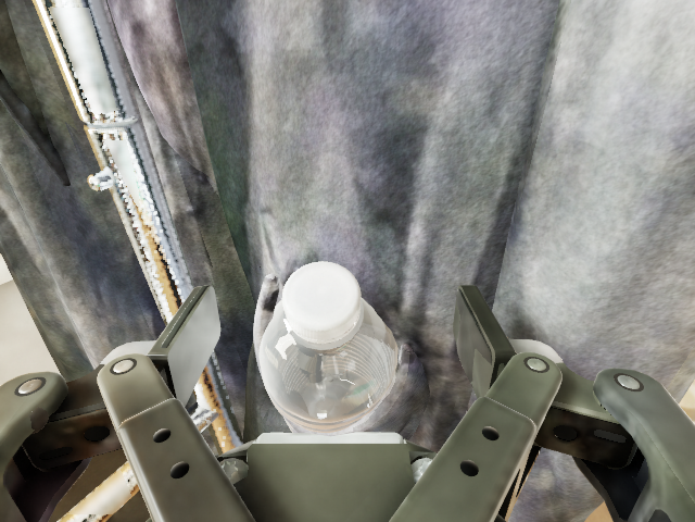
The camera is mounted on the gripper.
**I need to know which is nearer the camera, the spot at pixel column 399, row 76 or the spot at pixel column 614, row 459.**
the spot at pixel column 614, row 459

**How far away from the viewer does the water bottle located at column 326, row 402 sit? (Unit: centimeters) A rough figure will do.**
approximately 16 centimetres

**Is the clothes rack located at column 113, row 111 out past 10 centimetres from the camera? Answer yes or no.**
yes

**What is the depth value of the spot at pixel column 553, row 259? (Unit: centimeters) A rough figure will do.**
approximately 12 centimetres

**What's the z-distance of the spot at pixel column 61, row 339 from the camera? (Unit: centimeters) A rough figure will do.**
approximately 51 centimetres

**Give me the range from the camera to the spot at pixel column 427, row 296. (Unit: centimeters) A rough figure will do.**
approximately 16 centimetres

